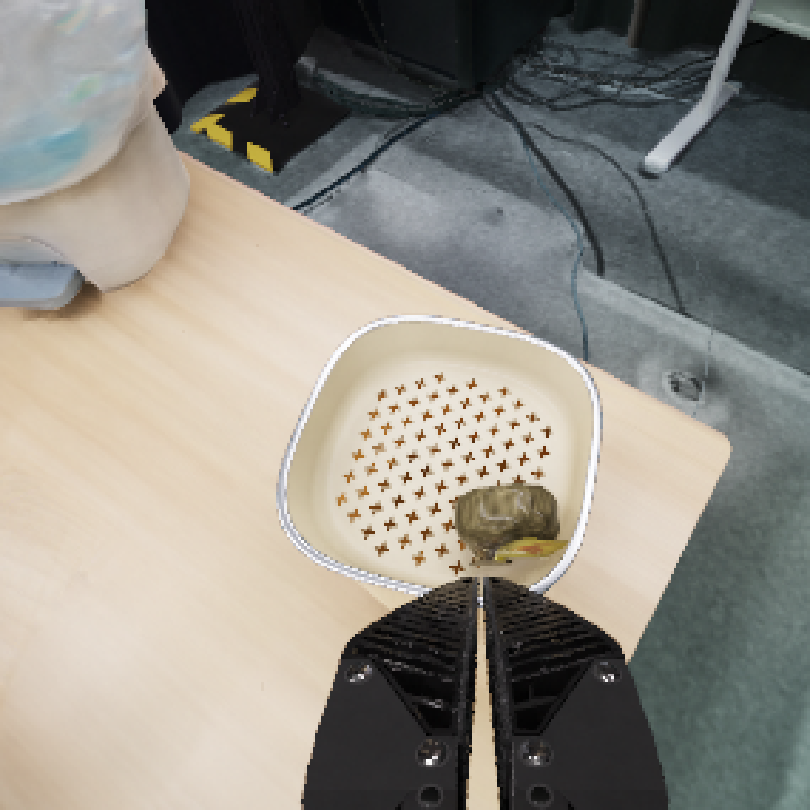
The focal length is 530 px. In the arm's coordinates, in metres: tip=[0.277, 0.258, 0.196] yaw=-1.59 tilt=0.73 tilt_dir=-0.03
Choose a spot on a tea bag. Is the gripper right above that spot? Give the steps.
Tea bag: at (504, 513)
Going straight down, the gripper lands at: (478, 650)
Gap right in the image ≈ 0.010 m
Gap up in the image ≈ 0.040 m
Image right, in the arm's axes = (cos(yaw), sin(yaw)) = (cos(-1.59), sin(-1.59)) = (-0.019, -1.000)
Image up, in the arm's axes = (-sin(yaw), cos(yaw)) = (1.000, -0.019)
Move = gap right × image right + gap up × image up = 0.010 × (-0.019, -1.000) + 0.040 × (1.000, -0.019) = (0.040, -0.011) m
New position = tip + move = (0.277, 0.258) + (0.040, -0.011) = (0.317, 0.247) m
Distance to move = √(0.040² + (-0.011)²) = 0.041 m
Lined up (within 0.02 m)? 0.041 ≥ 0.02, so no
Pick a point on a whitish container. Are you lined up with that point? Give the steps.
Whitish container: at (9, 7)
Going straight down, the gripper lands at: (478, 650)
Gap right in the image ≈ -0.262 m
Gap up in the image ≈ 0.318 m
Image right, in the arm's axes = (cos(yaw), sin(yaw)) = (cos(-1.59), sin(-1.59)) = (-0.019, -1.000)
Image up, in the arm's axes = (-sin(yaw), cos(yaw)) = (1.000, -0.019)
Move = gap right × image right + gap up × image up = -0.262 × (-0.019, -1.000) + 0.318 × (1.000, -0.019) = (0.323, 0.256) m
New position = tip + move = (0.277, 0.258) + (0.323, 0.256) = (0.600, 0.514) m
Distance to move = √(0.323² + 0.256²) = 0.412 m
Lined up (within 0.02 m)? 0.412 ≥ 0.02, so no
